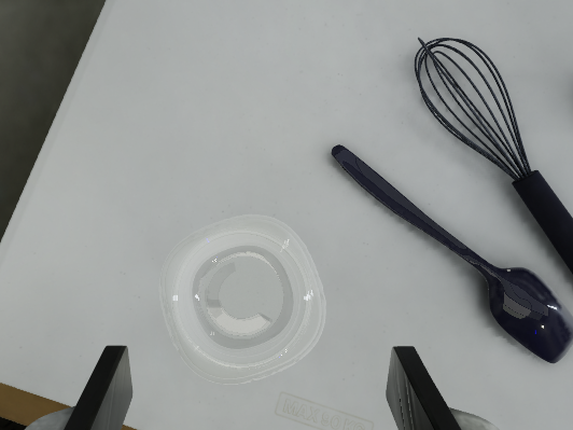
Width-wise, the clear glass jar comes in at 79 mm.
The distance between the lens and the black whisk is 334 mm.
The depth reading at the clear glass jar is 339 mm.
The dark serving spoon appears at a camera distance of 317 mm.
